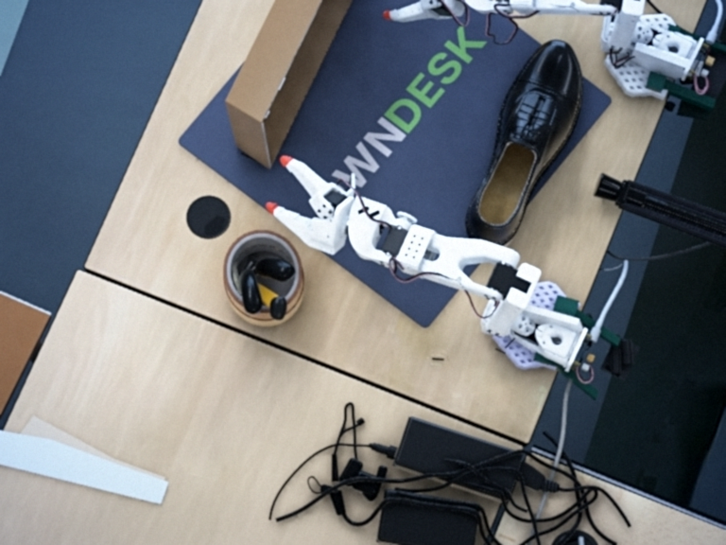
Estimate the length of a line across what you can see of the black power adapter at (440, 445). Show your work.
Actual size ≈ 5.7 cm
Edge pixels: (432, 472), (447, 427)
Apparent size = √((447 − 432)² + (472 − 427)²) = 47 px
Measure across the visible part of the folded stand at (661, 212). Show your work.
Actual size ≈ 3.9 cm
Edge pixels: (658, 223), (668, 194)
Apparent size = √((668 − 658)² + (223 − 194)²) = 31 px
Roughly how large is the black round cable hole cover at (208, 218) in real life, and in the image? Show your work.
Actual size ≈ 5.6 cm
Edge pixels: (208, 194), (208, 239)
Apparent size = 239 − 194 = 45 px
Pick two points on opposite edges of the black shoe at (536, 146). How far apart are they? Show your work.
Actual size ≈ 8.3 cm
Edge pixels: (496, 133), (559, 154)
Apparent size = √((559 − 496)² + (154 − 133)²) = 66 px
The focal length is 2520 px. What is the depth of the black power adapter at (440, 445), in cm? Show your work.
Distance = focal length × actual size ÷ apparent size = 2520 × 5.7 ÷ 47 = 305.6 cm
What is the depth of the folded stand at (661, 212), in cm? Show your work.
Distance = focal length × actual size ÷ apparent size = 2520 × 3.9 ÷ 31 = 317.0 cm
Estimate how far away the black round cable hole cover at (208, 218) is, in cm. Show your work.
Distance = focal length × actual size ÷ apparent size = 2520 × 5.6 ÷ 45 = 313.6 cm
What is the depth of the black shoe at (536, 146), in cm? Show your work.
Distance = focal length × actual size ÷ apparent size = 2520 × 8.3 ÷ 66 = 316.9 cm
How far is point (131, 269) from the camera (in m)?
3.105
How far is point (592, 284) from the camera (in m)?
3.108
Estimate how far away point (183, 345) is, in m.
3.086
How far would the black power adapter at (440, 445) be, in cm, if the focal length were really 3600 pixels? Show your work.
Distance = focal length × actual size ÷ apparent size = 3600 × 5.7 ÷ 47 = 436.6 cm
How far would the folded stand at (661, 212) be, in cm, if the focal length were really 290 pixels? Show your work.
Distance = focal length × actual size ÷ apparent size = 290 × 3.9 ÷ 31 = 36.5 cm
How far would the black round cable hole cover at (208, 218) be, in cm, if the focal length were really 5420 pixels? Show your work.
Distance = focal length × actual size ÷ apparent size = 5420 × 5.6 ÷ 45 = 674.5 cm
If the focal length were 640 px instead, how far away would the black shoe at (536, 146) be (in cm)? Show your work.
Distance = focal length × actual size ÷ apparent size = 640 × 8.3 ÷ 66 = 80.5 cm
